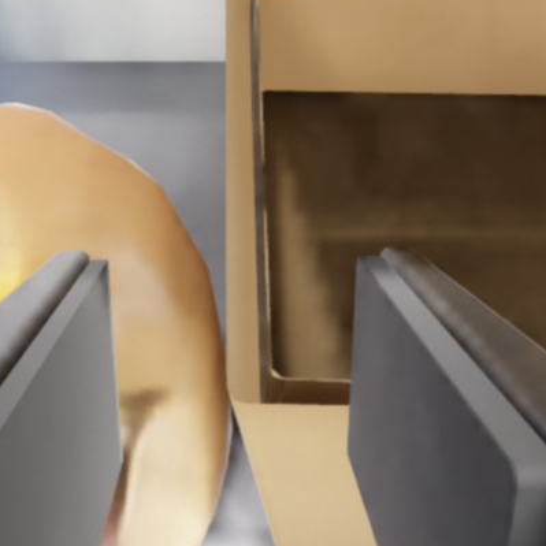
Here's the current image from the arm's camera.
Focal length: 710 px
Query: whats closer to the camera pixel 43,463 or pixel 106,143
Result: pixel 43,463
Query: I'd like the distance from the camera to pixel 378,530. I need it in cm. Roughly is fine.
Result: 8
Query: Looking at this photo, is pixel 92,112 or pixel 349,366 farther from where the picture was taken?
Result: pixel 92,112
Query: How far does the camera sit from pixel 367,437? I need it in cm. Roughly is fine.
Result: 8
